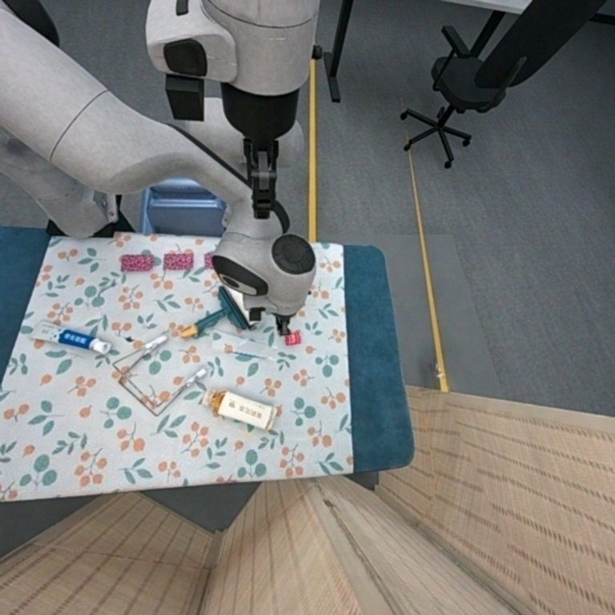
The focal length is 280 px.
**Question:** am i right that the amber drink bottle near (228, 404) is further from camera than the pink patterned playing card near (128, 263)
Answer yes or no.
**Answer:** no

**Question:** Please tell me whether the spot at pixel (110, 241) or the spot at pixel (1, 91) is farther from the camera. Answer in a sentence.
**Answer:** Comparing the spot at pixel (110, 241) with the spot at pixel (1, 91), the object at greater depth is the spot at pixel (110, 241).

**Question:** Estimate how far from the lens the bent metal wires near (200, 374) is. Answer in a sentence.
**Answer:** Measured from the camera, the bent metal wires near (200, 374) is 0.74 m away.

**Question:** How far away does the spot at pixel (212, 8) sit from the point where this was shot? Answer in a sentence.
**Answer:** In this image, the depth of the spot at pixel (212, 8) is roughly 0.19 m.

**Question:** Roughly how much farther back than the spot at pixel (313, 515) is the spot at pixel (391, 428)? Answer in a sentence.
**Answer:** The camera's distance to the spot at pixel (391, 428) is greater than its distance to the spot at pixel (313, 515) by 0.18 m.

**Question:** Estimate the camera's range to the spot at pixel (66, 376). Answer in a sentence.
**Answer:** The camera is separated from the spot at pixel (66, 376) by 0.71 m.

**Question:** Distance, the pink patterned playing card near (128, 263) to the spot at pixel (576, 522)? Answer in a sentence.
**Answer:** The pink patterned playing card near (128, 263) and the spot at pixel (576, 522) are 1.21 m apart.

